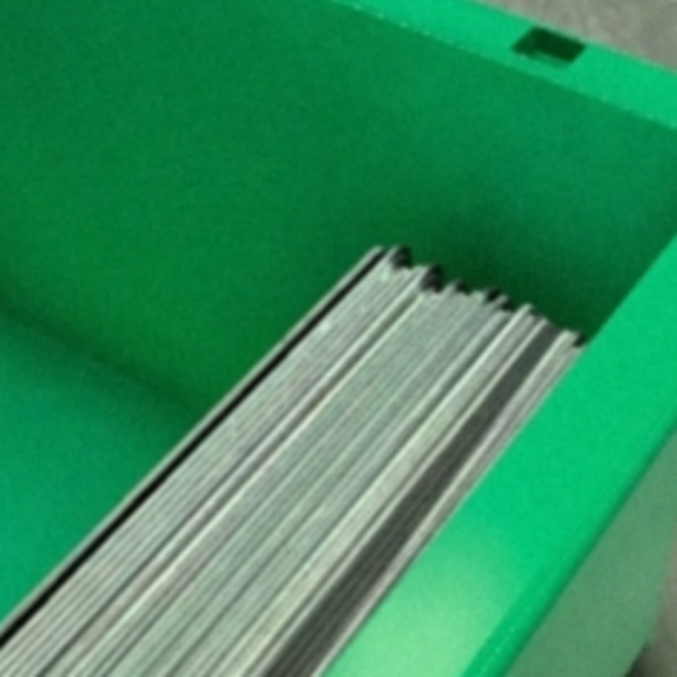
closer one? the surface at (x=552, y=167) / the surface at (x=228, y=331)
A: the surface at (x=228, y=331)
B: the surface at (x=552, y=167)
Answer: B
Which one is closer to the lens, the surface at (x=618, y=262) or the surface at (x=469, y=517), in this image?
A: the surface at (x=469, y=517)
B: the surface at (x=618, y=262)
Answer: A
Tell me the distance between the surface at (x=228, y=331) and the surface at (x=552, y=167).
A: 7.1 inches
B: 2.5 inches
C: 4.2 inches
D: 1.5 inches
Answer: B
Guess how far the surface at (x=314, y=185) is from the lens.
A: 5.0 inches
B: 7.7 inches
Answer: B
